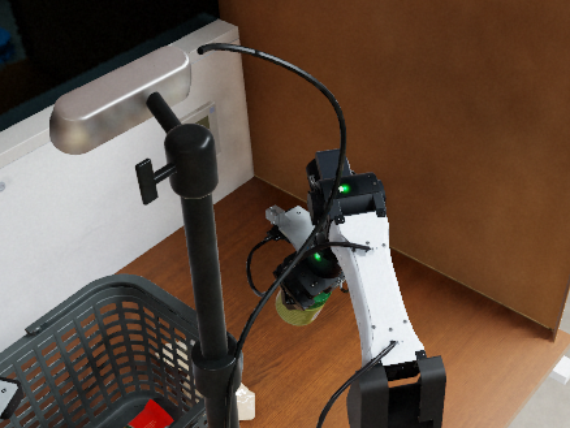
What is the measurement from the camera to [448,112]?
1354mm

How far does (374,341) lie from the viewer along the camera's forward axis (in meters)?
0.808

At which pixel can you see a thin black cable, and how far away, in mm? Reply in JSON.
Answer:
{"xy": [241, 340], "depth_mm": 532}

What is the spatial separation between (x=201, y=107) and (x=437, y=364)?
0.960m

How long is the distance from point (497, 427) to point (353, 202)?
62.3cm

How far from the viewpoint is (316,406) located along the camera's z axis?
4.454 feet

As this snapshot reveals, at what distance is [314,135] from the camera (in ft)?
5.353

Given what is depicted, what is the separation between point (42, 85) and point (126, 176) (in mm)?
249

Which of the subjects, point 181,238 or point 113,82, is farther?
point 181,238

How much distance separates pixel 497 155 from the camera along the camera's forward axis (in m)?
1.331

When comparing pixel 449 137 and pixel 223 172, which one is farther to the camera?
pixel 223 172

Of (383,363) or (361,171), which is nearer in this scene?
(383,363)

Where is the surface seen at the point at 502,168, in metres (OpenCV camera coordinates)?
(0.371, -0.078, 1.338)

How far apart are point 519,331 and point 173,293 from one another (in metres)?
0.678

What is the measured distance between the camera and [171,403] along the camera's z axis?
4.347 feet

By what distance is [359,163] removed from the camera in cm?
157.9

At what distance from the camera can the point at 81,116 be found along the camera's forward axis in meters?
0.405

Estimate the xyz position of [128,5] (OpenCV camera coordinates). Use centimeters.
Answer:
(-28.1, -37.4, 144.7)
